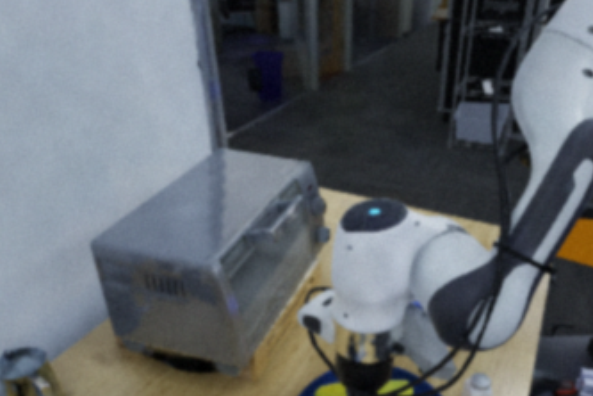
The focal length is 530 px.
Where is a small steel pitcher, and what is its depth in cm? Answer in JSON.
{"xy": [18, 389], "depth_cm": 74.0}
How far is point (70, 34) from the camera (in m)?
0.854
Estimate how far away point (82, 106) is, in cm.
90.3
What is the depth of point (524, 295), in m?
0.528
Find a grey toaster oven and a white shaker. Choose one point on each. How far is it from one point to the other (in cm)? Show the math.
Grey toaster oven: pixel (266, 234), depth ≈ 76.3 cm
White shaker: pixel (474, 395), depth ≈ 78.7 cm
Offset in the image plane ≈ 38.7 cm
Depth offset = 78.7 - 76.3 = 2.4 cm
Distance = sqrt(offset in the image plane^2 + depth offset^2) = sqrt(38.7^2 + 2.4^2) = 38.8 cm
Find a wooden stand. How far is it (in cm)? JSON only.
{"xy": [314, 279], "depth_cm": 104.3}
